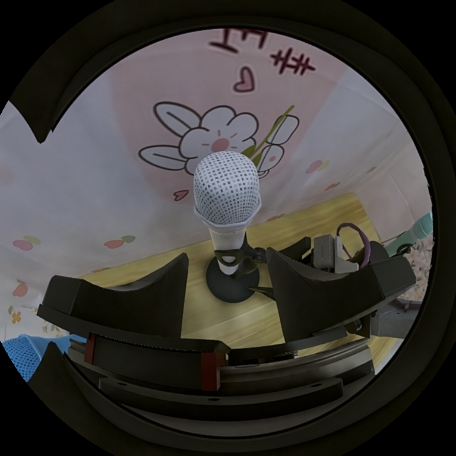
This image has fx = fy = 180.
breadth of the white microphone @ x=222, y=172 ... 0.05 m
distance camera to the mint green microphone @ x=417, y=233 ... 0.21 m
